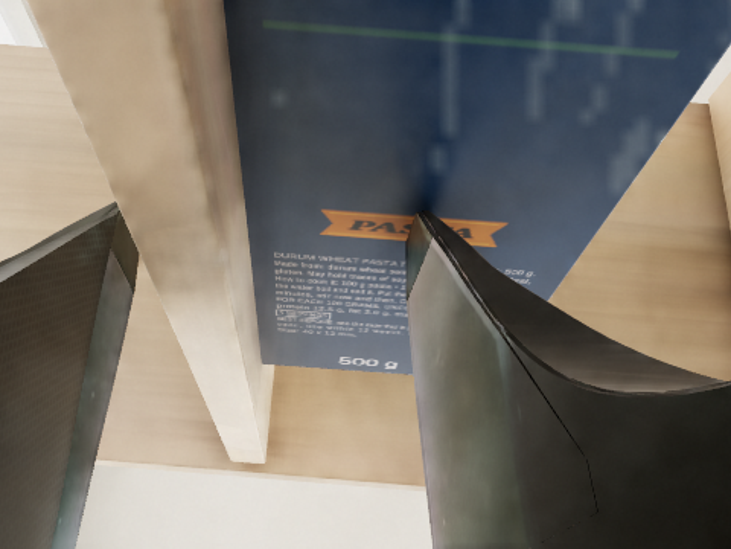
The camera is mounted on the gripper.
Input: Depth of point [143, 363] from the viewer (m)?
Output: 0.30 meters
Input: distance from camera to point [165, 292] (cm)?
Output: 13 centimeters
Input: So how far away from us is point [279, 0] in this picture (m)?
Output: 0.10 meters
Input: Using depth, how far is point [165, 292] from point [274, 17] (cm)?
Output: 5 centimeters
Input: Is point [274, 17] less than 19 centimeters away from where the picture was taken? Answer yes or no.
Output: Yes
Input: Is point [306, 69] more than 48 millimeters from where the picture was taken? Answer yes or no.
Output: Yes
